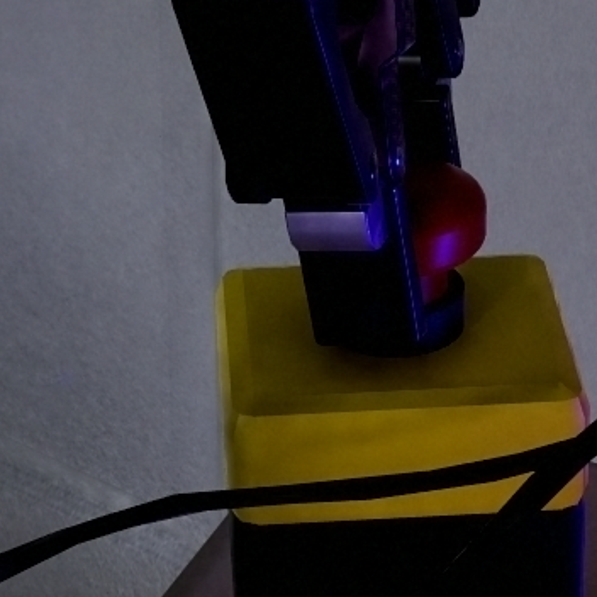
Question: Can you tell me whether pixel column 365, row 229 or pixel column 48, row 474 is closer to the camera?
Answer: pixel column 365, row 229

Question: Depth check: is pixel column 99, row 155 in front of pixel column 479, row 384 from the camera's point of view?
Answer: no

Question: From the camera, how far is pixel column 333, row 24?
Answer: approximately 49 centimetres

Question: Pixel column 514, row 238 and pixel column 22, row 423: which is further from the camera?
Answer: pixel column 22, row 423

Question: Between pixel column 22, row 423 and pixel column 479, row 384, what's the distance?
Answer: approximately 149 centimetres

